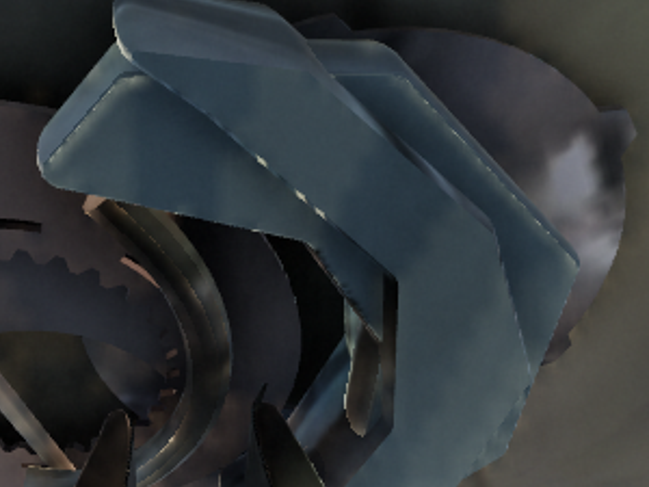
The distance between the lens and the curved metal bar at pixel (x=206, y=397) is 10.4 centimetres.
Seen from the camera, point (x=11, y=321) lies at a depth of 10.1 centimetres.
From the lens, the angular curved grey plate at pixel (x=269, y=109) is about 6.4 centimetres away.
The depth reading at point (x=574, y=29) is 10.3 centimetres.
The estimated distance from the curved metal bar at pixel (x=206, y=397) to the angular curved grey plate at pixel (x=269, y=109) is 6.0 centimetres.
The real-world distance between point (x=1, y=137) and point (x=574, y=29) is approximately 8.4 centimetres.
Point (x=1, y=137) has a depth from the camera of 7.8 centimetres.
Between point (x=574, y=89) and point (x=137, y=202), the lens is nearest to point (x=137, y=202).
